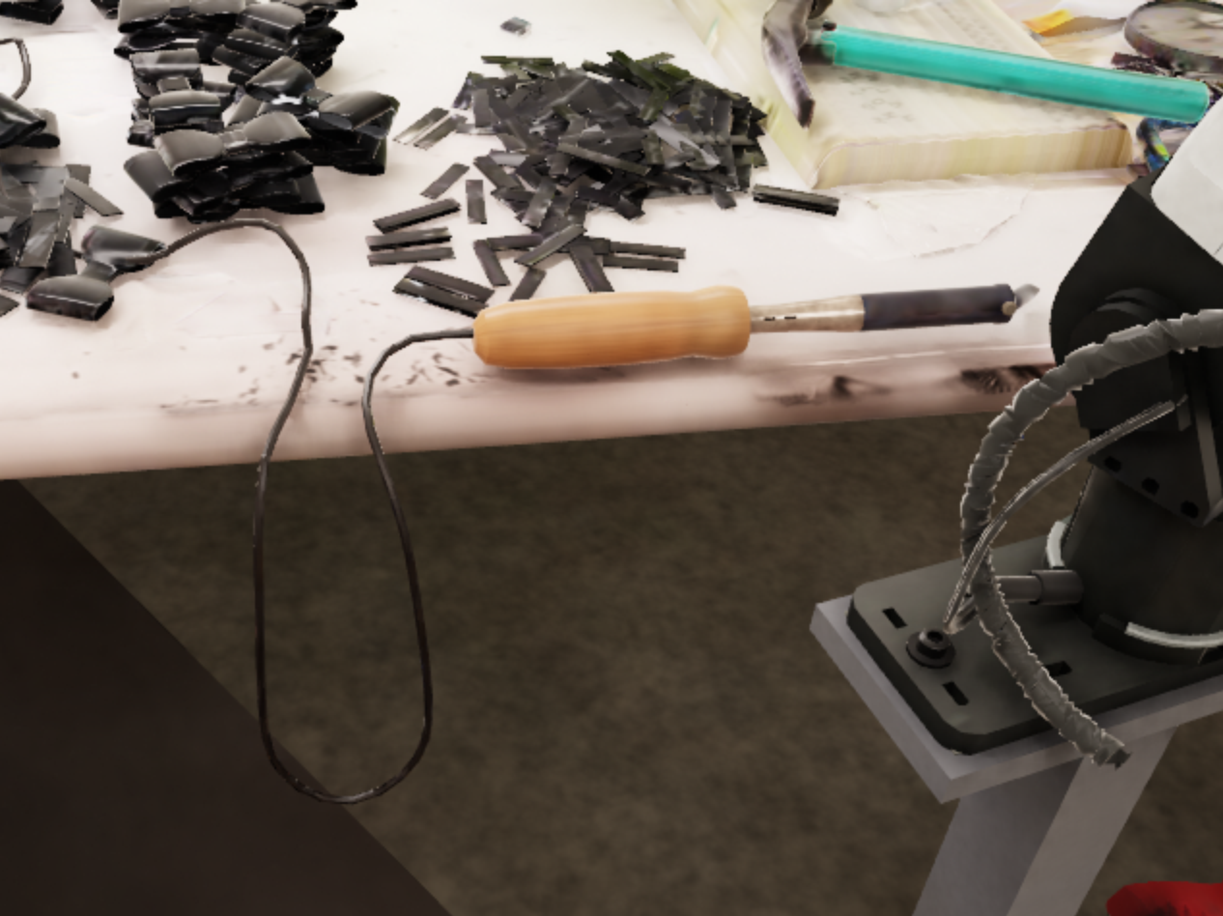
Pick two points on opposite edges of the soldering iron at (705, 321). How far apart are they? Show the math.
Real size ≈ 23.5 cm
Edge pixels: (473, 337), (1027, 301)
Size in the image = sqrt((1027 - 473)^2 + (337 - 301)^2) = 555 px
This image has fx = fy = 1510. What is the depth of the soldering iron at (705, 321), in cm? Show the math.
Depth = focal length * real size / size in the image = 1510 * 23.5 / 555 = 63.9 cm
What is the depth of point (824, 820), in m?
1.330
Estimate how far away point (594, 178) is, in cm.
73.1
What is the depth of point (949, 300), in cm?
63.3
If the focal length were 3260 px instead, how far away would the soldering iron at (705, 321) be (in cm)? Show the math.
Depth = focal length * real size / size in the image = 3260 * 23.5 / 555 = 138.0 cm
